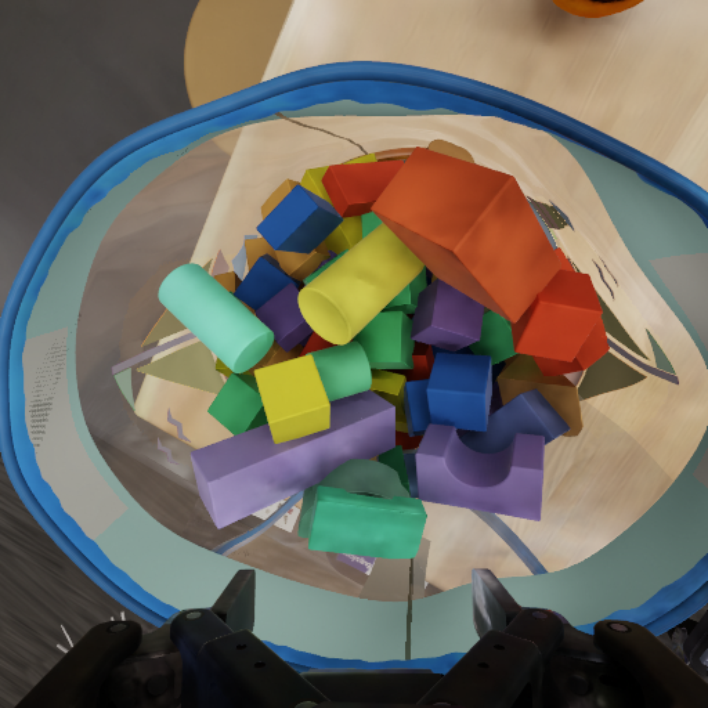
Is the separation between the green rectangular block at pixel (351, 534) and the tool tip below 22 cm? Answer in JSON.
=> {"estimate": true}
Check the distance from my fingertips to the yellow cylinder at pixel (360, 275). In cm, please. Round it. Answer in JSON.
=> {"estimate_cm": 15}
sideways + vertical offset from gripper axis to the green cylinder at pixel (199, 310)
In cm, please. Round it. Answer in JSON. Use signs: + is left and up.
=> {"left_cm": 10, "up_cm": 13}
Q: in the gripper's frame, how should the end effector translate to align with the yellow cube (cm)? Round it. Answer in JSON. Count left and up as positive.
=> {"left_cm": 3, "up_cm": 7}
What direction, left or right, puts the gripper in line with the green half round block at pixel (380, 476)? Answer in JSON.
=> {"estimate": "right"}
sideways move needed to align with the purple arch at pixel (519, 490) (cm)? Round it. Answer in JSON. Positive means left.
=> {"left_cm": -9}
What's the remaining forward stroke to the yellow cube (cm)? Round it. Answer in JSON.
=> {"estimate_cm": 7}
